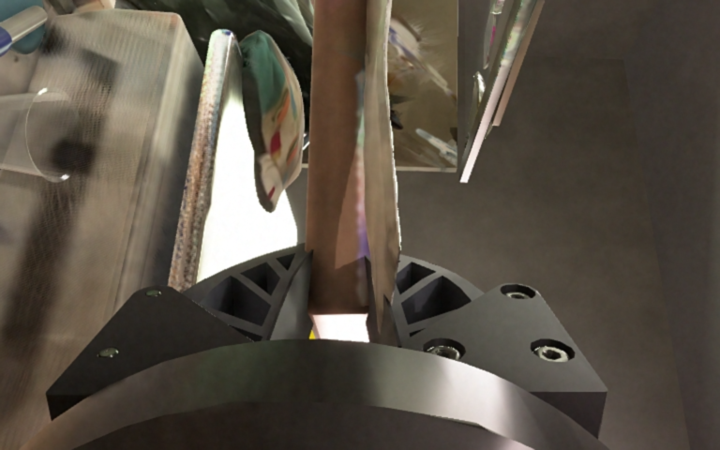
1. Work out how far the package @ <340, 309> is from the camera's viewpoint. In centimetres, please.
13.4 cm.
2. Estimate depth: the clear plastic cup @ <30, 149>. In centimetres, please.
29.6 cm.
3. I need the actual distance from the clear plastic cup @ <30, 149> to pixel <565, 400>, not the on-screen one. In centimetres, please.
31.3 cm.
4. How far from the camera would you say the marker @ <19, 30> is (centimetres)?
28.5 cm.
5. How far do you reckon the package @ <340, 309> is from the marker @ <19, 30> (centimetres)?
26.0 cm.
